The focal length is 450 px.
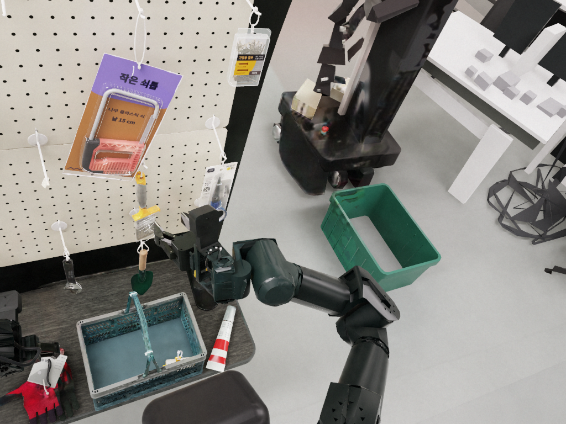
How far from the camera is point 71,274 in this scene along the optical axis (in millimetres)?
1111

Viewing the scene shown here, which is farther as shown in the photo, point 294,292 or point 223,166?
point 223,166

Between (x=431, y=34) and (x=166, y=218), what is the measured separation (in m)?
1.808

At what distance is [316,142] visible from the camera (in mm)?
2869

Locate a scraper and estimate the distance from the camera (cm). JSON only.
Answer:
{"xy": [147, 222], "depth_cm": 104.9}

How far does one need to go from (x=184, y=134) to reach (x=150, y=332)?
26.71 inches

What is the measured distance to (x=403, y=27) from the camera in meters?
2.360

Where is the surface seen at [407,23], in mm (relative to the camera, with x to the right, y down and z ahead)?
(637, -969, 2329)

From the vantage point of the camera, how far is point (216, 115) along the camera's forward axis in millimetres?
999

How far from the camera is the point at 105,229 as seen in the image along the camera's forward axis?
1.164 m

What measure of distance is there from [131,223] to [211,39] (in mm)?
562

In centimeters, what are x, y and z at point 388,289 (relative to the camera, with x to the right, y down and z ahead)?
(58.7, 43.0, 253.0)

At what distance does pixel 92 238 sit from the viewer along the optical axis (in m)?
1.174

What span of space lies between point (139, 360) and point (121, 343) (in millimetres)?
77

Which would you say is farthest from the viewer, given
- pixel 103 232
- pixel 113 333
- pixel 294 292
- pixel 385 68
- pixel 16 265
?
pixel 385 68

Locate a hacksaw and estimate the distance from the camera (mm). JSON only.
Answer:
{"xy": [117, 95], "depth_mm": 743}

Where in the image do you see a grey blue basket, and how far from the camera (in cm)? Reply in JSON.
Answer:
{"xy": [139, 355], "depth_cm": 132.7}

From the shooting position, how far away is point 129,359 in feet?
4.308

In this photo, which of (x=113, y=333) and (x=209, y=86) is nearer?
(x=209, y=86)

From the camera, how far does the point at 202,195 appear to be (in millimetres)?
1068

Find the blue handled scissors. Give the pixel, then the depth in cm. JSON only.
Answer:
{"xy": [217, 192], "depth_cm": 107.5}
